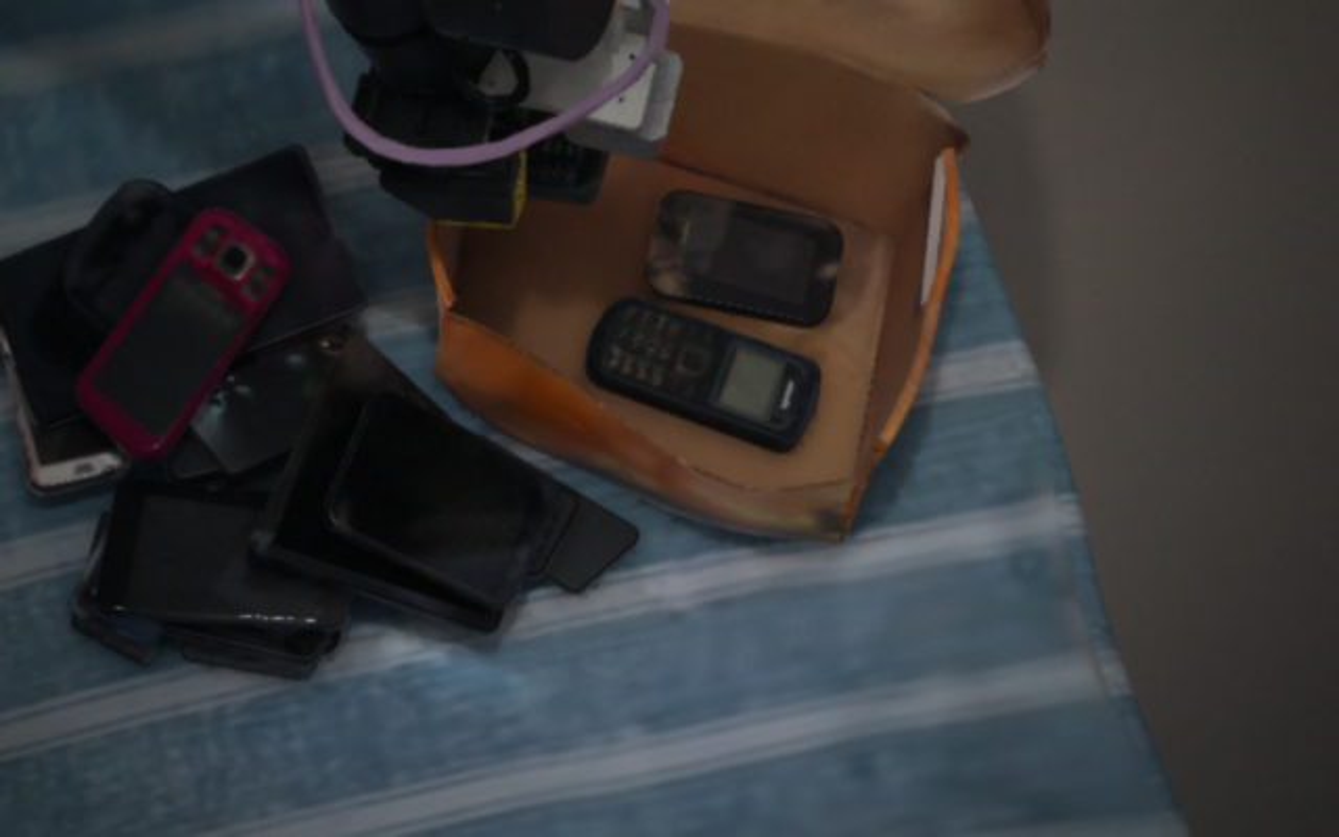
Work out how long the pink phone seen at [155, 358] is. Use m.
0.11

Determine the distance from the black slab seen at [287, 547] to the black keypad phone seen at [634, 350]. Use m.
0.19

Camera distance of the white phone seen at [84, 440] in m?
2.20

